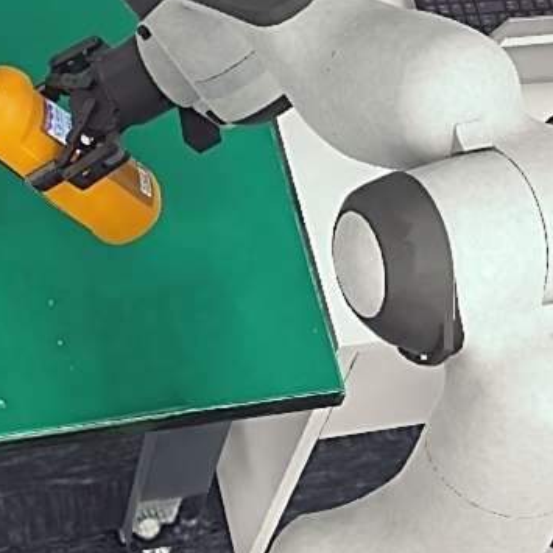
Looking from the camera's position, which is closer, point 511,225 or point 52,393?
point 511,225

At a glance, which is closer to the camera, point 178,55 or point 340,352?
point 178,55

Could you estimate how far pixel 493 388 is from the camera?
3.467 feet

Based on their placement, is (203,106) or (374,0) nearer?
(374,0)

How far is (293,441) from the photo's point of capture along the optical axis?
2.05 m

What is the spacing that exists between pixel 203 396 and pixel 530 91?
1.848 ft

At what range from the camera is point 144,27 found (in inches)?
58.29

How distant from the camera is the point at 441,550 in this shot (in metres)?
1.15

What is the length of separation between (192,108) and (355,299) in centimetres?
54.6

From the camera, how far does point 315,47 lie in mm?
1181

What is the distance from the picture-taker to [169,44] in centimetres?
137.5

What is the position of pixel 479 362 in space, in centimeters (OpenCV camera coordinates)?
(12.5, 5.3, 106.4)

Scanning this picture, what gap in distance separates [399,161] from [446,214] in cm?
10.7

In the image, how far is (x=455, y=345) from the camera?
41.56 inches

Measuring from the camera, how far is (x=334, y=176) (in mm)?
1893

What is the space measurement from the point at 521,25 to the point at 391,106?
2.242 feet

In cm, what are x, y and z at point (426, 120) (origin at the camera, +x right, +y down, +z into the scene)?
(9.5, -9.9, 108.7)
